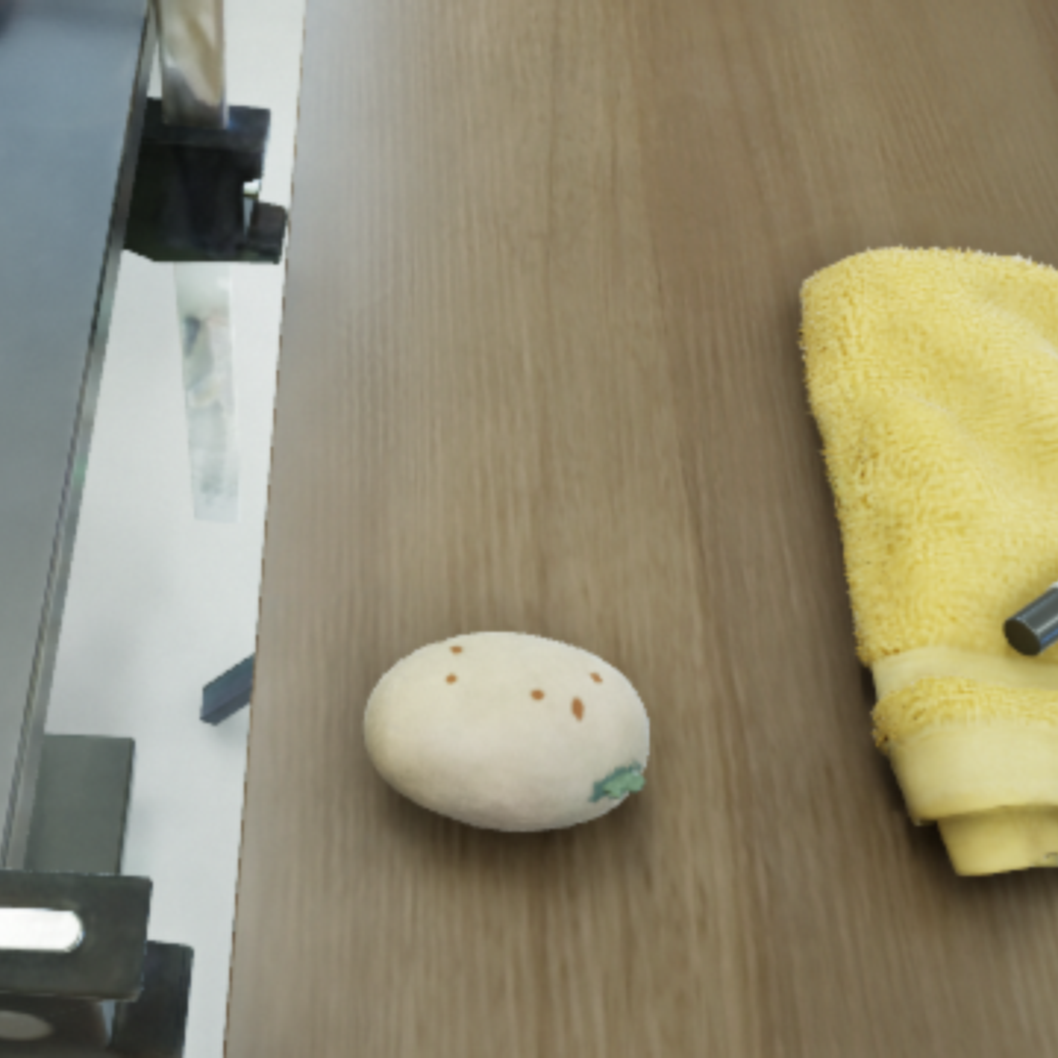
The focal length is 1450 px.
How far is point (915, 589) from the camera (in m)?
0.33
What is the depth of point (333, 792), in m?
0.32
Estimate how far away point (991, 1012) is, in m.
0.29
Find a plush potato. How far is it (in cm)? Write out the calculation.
Pixel: (459, 727)
Edge pixels: (365, 731), (648, 731)
Apparent size = 648 - 365 = 283 px
Real size ≈ 5.9 cm
Depth = focal length × real size / apparent size = 1450 × 5.9 / 283 = 30.2 cm
